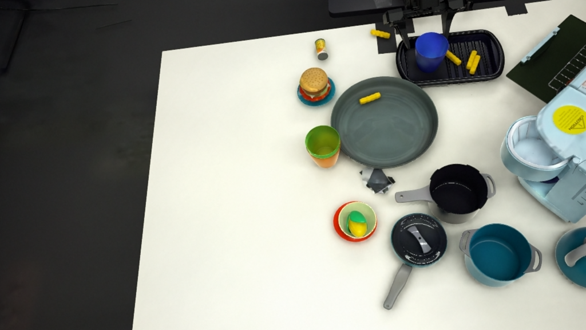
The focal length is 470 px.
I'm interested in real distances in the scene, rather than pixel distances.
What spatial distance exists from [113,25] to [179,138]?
1.568 m

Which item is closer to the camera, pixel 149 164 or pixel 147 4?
pixel 149 164

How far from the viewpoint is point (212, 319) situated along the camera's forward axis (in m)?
1.018

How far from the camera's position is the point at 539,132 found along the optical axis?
2.852 feet

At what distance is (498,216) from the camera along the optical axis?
102.1cm

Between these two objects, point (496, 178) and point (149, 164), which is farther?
point (149, 164)

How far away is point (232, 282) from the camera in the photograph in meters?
1.047

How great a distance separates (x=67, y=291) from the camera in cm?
188.9

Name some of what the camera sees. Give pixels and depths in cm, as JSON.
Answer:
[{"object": "blue cup", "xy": [436, 42], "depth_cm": 117.4}, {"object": "green cup", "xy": [315, 140], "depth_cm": 110.5}, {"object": "black pot", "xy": [458, 189], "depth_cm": 105.7}, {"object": "teal pot", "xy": [486, 248], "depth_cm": 99.3}, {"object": "toy food", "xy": [356, 229], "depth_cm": 99.1}, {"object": "grey round pan", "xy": [391, 121], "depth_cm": 115.3}]

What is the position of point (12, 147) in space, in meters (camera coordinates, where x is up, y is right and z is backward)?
(0.083, -1.326, -2.245)

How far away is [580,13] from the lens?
121.2 cm

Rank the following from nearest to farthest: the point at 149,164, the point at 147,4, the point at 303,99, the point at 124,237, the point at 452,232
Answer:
the point at 452,232 → the point at 303,99 → the point at 124,237 → the point at 149,164 → the point at 147,4

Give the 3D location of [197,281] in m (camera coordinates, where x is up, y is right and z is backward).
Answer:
(-0.260, -0.213, -1.060)

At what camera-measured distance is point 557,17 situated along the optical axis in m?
1.217

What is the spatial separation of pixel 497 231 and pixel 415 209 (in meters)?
0.172

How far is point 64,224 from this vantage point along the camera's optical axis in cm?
202.3

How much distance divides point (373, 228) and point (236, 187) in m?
0.348

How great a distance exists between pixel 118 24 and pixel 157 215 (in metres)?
1.704
